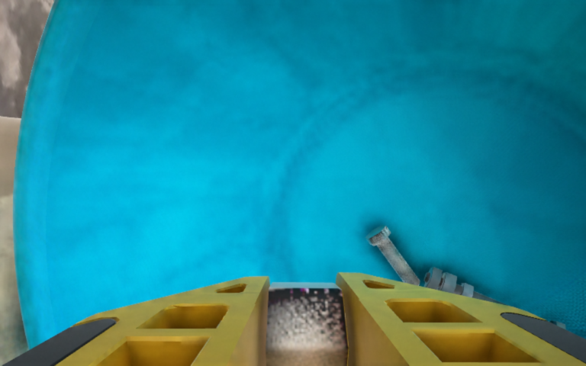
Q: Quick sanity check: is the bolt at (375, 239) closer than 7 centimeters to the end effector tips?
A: no
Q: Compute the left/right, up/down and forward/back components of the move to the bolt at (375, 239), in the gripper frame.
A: right by 4.5 centimeters, down by 4.0 centimeters and forward by 10.1 centimeters
